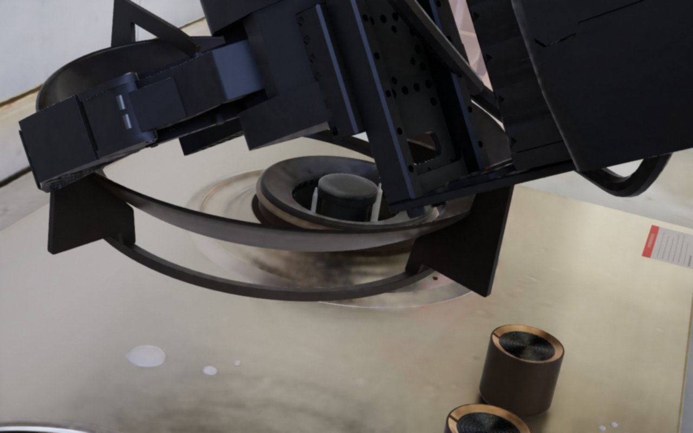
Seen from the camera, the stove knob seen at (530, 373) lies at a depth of 0.58 meters.
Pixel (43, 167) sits 0.41 meters from the camera.
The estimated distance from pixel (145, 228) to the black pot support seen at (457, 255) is 0.30 meters.
